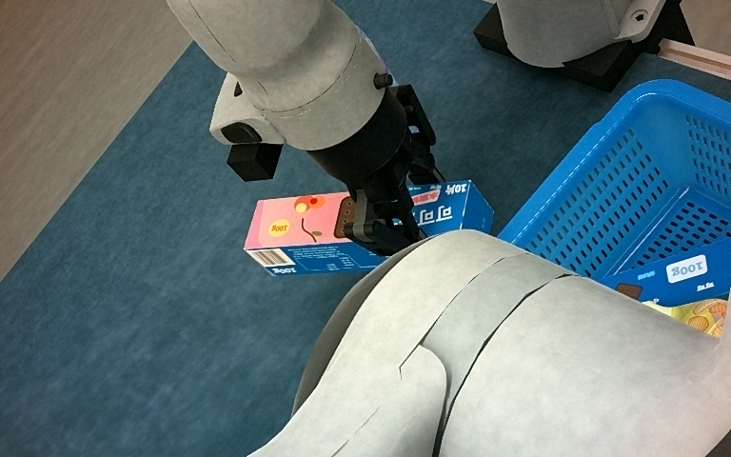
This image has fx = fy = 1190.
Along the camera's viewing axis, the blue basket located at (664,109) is 98 centimetres out.
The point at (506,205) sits 112 centimetres from the camera.
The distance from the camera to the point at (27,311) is 136 centimetres.
